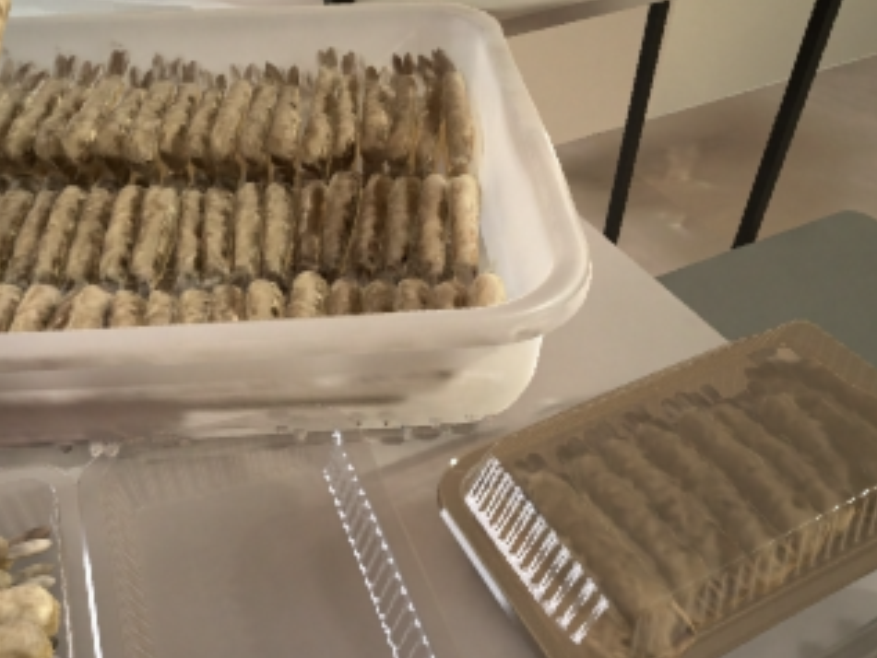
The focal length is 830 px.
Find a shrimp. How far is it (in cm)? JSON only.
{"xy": [4, 651], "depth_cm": 26.7}
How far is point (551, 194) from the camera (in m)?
0.373
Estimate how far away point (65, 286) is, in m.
0.441
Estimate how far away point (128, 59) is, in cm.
52.7
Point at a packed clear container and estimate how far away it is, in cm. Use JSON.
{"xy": [598, 565], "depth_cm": 26.1}
